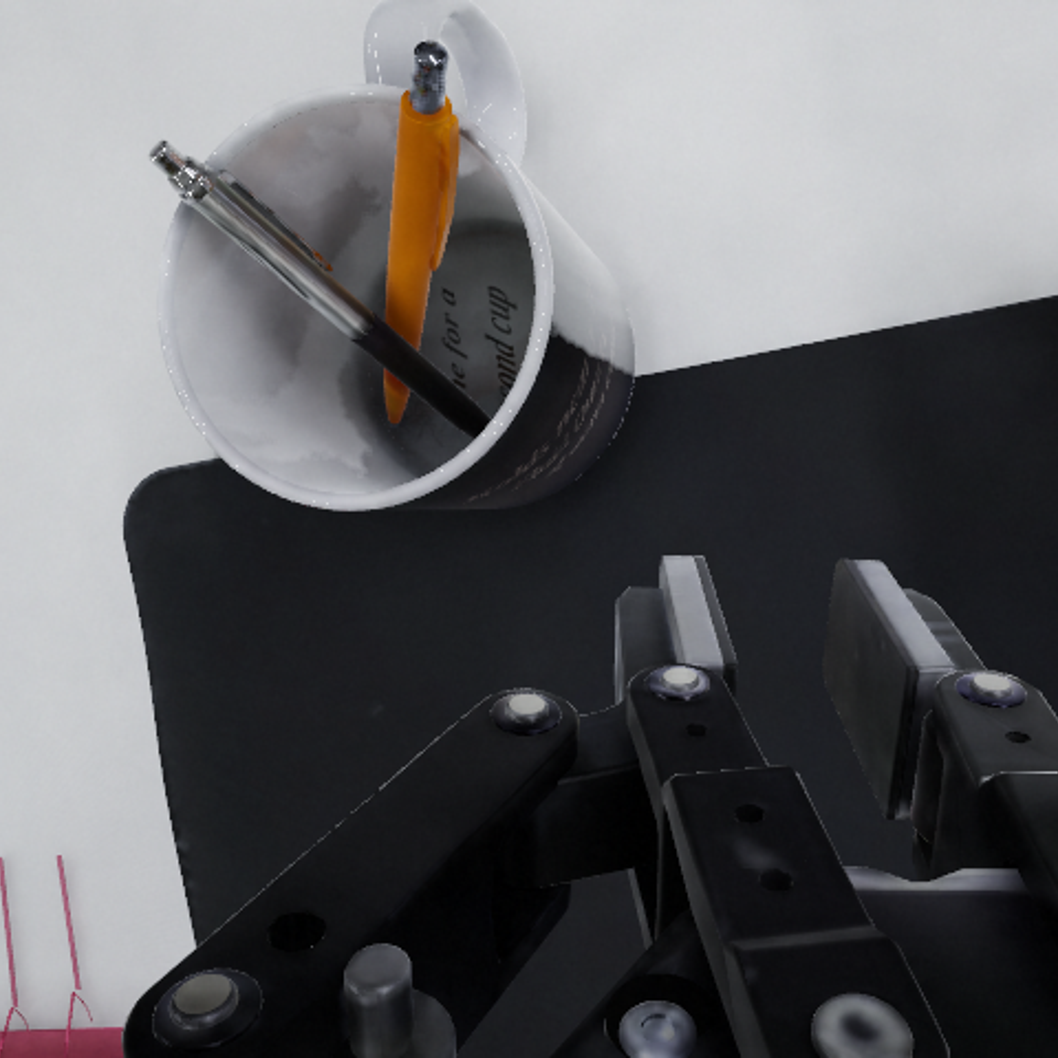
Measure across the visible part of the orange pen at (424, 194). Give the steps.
Actual size ≈ 1.3 cm
Opposite edges: (392, 192), (453, 197)
Size in the image = √((453 − 392)² + (197 − 192)²) = 61 px
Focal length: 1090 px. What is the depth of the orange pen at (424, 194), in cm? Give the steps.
Depth = focal length × actual size ÷ size in the image = 1090 × 1.3 ÷ 61 = 23.2 cm
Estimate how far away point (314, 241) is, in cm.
27.8
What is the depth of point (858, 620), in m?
0.15
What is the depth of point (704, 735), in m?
0.12
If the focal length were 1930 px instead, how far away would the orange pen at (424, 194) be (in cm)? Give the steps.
Depth = focal length × actual size ÷ size in the image = 1930 × 1.3 ÷ 61 = 41.1 cm
